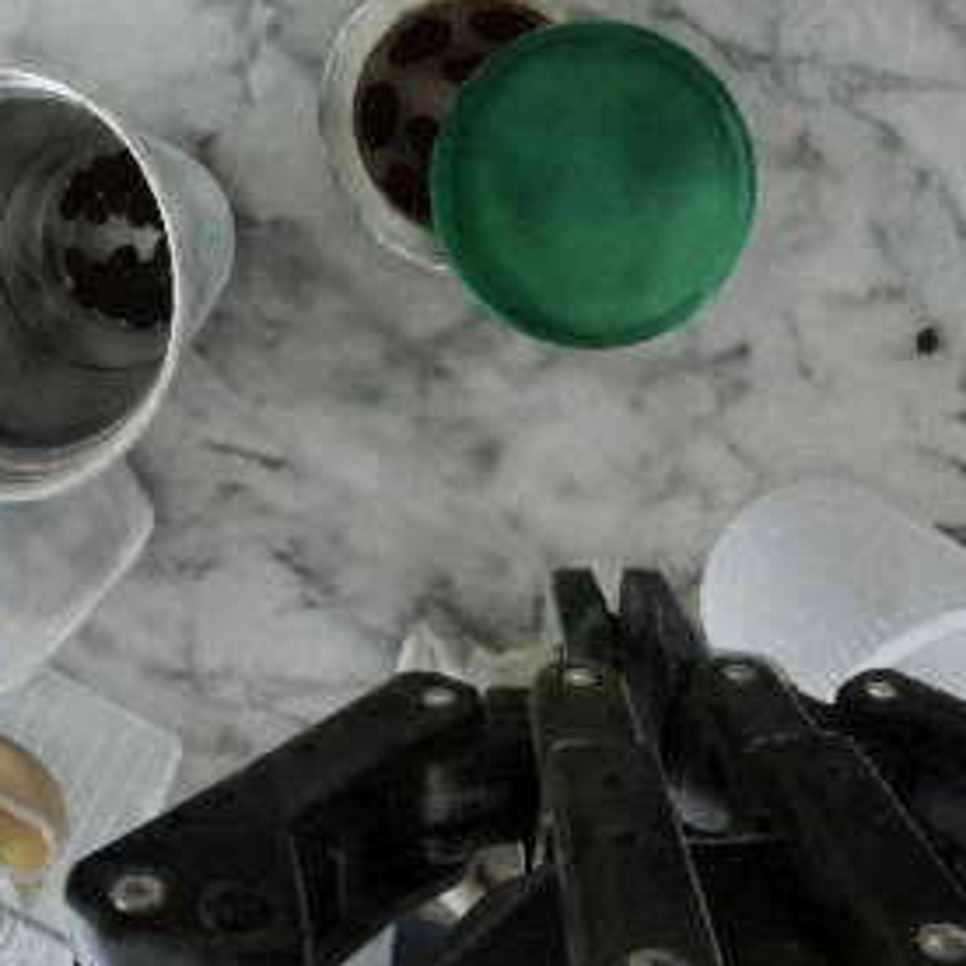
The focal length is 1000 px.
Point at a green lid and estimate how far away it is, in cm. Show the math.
Location: (614, 194)
Opposite edges: (593, 21), (593, 350)
Span in the image = 350 - 21 = 329 px
True span ≈ 8.5 cm
Distance from the camera = focal length · true span / span in the image = 1000 · 8.5 / 329 = 25.8 cm
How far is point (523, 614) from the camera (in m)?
0.355
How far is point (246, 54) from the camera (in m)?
0.302
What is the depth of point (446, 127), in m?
0.237
